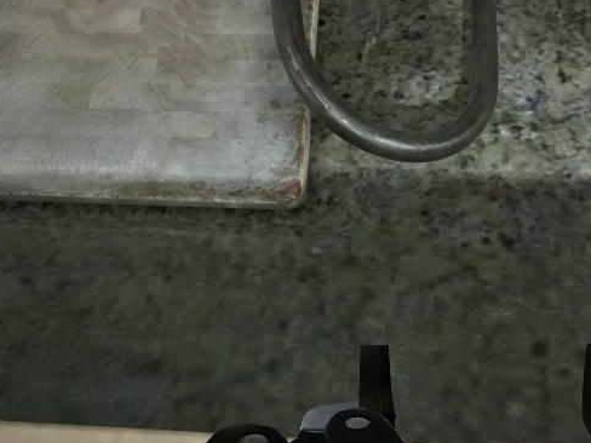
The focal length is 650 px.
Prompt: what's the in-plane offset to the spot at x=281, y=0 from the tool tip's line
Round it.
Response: 0.09 meters to the left and 0.14 meters up should do it.

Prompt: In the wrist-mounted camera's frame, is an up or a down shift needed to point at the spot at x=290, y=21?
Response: In the picture, up.

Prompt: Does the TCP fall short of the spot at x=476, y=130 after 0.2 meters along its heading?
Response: Yes.

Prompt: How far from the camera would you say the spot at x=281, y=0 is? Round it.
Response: Approximately 0.51 meters.

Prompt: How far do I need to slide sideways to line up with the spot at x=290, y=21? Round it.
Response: From here, 0.09 meters to the left.

